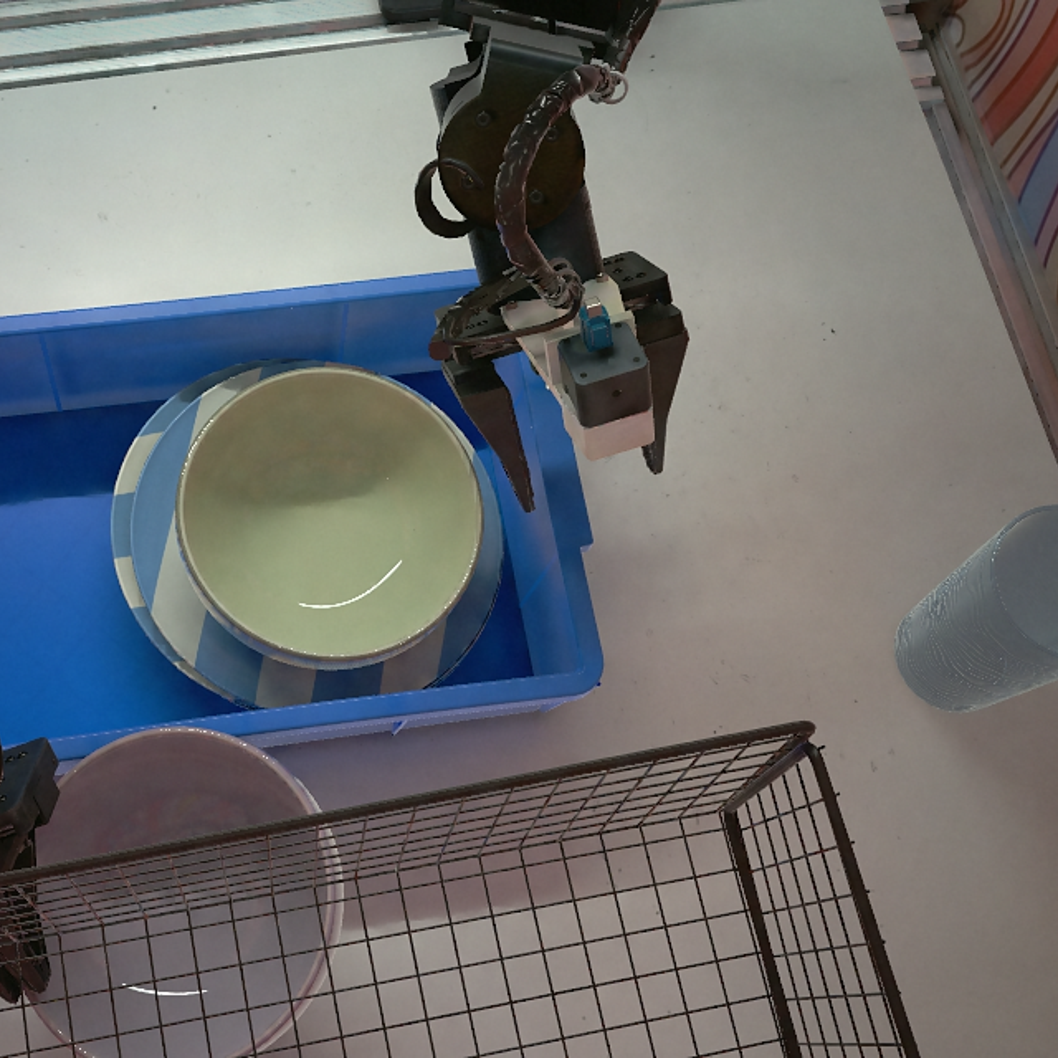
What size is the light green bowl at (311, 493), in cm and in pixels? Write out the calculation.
Actual size ≈ 15.5 cm
Opposite edges: (175, 518), (484, 518)
Size in pixels = 484 - 175 = 309 px
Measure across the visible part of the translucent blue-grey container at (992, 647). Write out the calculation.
Actual size ≈ 8.1 cm
Opposite edges: (990, 539), (1048, 682)
Size in pixels = √((1048 - 990)² + (682 - 539)²) = 154 px
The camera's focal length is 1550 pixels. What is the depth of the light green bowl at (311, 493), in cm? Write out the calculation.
Depth = focal length × actual size / size in pixels = 1550 × 15.5 / 309 = 77.8 cm
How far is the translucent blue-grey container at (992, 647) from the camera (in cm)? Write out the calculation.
Depth = focal length × actual size / size in pixels = 1550 × 8.1 / 154 = 81.5 cm
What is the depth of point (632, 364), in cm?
61.7
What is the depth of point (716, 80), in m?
1.02
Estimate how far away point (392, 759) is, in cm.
84.9
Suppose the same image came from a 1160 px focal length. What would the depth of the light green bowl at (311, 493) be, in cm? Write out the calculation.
Depth = focal length × actual size / size in pixels = 1160 × 15.5 / 309 = 58.2 cm
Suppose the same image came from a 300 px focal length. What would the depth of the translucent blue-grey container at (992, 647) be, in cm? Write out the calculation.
Depth = focal length × actual size / size in pixels = 300 × 8.1 / 154 = 15.8 cm
